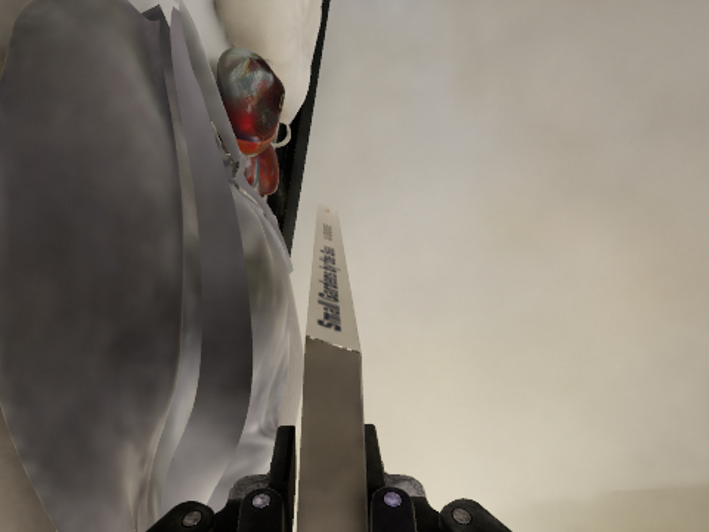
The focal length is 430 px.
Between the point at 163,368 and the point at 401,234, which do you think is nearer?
the point at 163,368

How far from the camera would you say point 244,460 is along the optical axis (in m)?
0.309

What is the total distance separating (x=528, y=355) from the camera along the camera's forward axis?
55.3 cm

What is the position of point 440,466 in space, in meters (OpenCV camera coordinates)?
(0.105, 0.247, 0.537)

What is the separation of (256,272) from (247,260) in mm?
17

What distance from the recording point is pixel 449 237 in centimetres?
56.6

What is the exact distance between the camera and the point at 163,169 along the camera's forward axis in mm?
163

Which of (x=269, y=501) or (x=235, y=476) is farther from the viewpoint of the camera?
(x=235, y=476)

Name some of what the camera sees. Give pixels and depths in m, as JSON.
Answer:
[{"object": "white book", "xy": [343, 504], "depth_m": 0.129}]

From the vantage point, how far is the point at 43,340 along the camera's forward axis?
0.130 meters

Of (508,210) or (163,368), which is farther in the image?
(508,210)

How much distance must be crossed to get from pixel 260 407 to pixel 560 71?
1.872 ft

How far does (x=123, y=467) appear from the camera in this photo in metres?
0.150

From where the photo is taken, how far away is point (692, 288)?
22.24 inches

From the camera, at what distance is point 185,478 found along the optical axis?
182mm

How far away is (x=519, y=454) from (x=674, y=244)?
330mm

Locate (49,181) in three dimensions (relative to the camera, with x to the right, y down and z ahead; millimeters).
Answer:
(-97, -27, 129)

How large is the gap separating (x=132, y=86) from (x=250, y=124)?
0.221m
